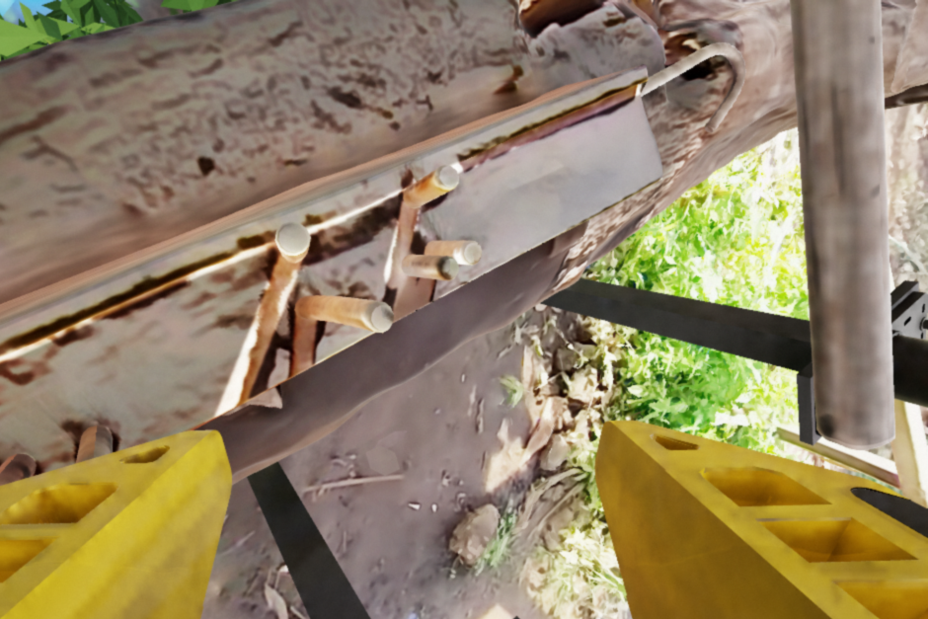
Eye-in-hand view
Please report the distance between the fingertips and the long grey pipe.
21.1 cm.
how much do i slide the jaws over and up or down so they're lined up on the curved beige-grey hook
Right by 18.3 cm and up by 3.8 cm.
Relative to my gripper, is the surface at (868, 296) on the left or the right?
Right.
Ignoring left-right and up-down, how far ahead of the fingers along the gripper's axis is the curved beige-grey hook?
30.6 cm.
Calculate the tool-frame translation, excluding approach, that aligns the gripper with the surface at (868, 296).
Right by 18.1 cm and down by 3.1 cm.
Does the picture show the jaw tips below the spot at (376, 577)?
No.
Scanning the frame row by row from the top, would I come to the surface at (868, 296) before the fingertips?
Yes.
